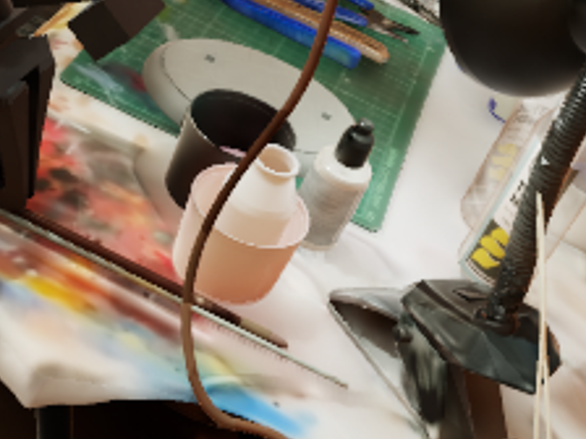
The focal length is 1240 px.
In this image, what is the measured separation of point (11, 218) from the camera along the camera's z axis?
0.659 meters

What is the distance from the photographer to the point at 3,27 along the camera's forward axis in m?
0.602

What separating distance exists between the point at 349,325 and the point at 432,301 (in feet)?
0.180

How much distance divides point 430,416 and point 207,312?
12.9cm

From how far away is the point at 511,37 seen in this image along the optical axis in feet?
1.906

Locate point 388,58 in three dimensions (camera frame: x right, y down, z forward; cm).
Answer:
(7.3, -12.2, 93.6)

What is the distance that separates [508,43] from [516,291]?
12.4 cm

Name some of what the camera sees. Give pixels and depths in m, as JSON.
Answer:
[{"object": "white bottle", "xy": [344, 189], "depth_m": 0.702}]

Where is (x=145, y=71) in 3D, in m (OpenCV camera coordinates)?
(-0.094, -0.095, 0.799)

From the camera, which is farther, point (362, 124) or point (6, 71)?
point (362, 124)

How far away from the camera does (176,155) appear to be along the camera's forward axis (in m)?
0.715

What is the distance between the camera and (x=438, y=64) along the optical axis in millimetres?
959

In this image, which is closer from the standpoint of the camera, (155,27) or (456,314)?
(456,314)

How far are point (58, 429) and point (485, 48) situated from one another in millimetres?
367

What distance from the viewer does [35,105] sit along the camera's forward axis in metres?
0.640

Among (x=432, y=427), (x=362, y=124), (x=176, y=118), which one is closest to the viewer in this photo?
(x=432, y=427)

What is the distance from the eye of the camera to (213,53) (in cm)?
81.6

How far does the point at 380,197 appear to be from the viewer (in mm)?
796
